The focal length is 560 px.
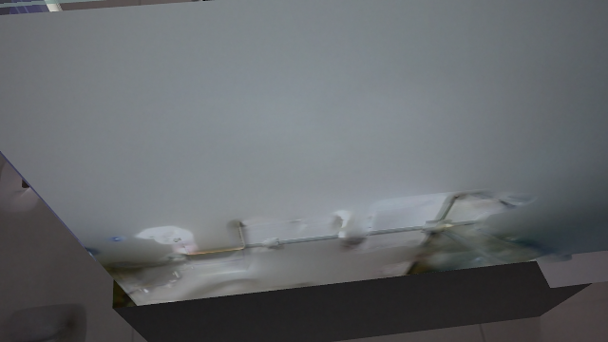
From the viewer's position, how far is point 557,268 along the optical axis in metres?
1.336

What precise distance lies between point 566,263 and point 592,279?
0.216 ft

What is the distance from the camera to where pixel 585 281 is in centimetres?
132.3

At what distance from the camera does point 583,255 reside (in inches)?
53.29

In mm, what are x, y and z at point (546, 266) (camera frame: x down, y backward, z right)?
(228, -1337, 579)

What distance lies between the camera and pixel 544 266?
52.63 inches

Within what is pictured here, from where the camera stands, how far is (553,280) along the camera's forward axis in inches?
52.03

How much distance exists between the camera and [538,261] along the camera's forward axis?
1.342 metres

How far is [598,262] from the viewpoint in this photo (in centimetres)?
134.6

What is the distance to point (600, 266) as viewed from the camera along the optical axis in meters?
1.342

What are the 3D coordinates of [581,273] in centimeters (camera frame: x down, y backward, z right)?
(24.3, -133.2, 66.0)

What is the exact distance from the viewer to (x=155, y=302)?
1.273 metres

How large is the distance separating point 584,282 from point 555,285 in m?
0.072

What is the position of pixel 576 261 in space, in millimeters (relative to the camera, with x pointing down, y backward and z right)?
(218, -1345, 653)
